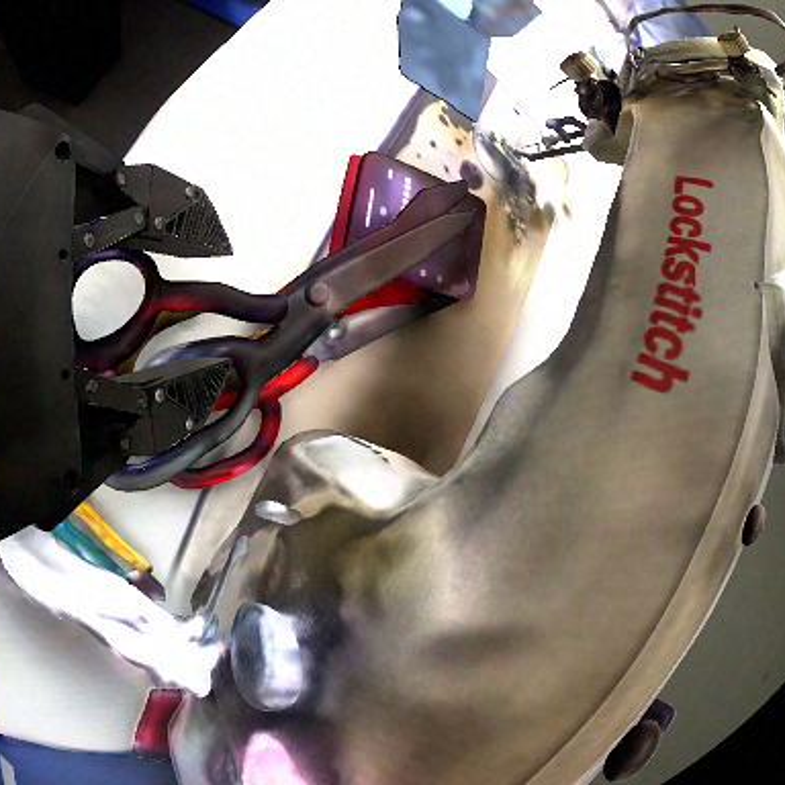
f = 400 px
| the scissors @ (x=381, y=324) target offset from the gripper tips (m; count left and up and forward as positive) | -0.078, -0.008, +0.103 |
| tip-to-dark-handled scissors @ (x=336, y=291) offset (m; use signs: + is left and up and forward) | -0.057, +0.013, +0.037 |
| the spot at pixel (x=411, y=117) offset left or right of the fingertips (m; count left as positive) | -0.103 |
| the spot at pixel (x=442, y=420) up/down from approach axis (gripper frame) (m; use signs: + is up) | -0.091 |
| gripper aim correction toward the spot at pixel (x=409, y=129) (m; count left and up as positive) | -0.101, +0.153 |
